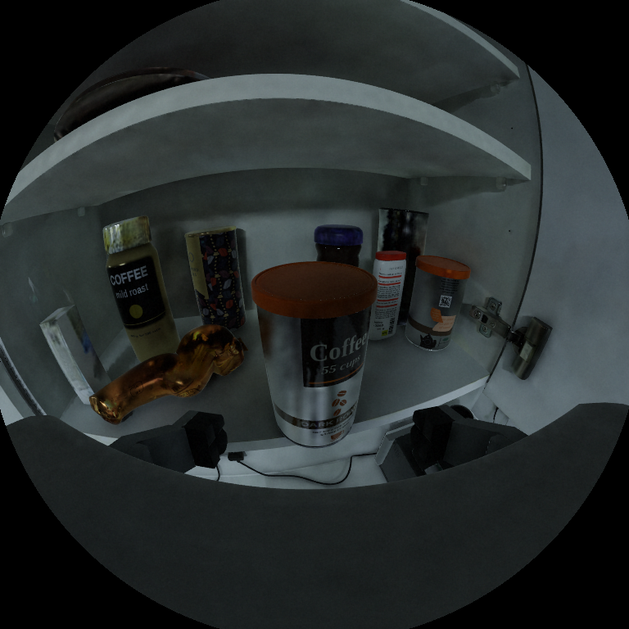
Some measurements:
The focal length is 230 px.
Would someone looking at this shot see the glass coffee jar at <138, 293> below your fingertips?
no
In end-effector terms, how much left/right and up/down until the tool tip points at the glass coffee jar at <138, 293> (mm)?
205 millimetres left, 66 millimetres up
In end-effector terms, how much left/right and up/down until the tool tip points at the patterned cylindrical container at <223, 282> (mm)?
125 millimetres left, 81 millimetres up
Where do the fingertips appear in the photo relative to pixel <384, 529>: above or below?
above
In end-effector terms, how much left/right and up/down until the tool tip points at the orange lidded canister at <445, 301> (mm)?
157 millimetres right, 56 millimetres up
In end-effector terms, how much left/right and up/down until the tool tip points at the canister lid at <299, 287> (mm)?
10 millimetres left, 60 millimetres up
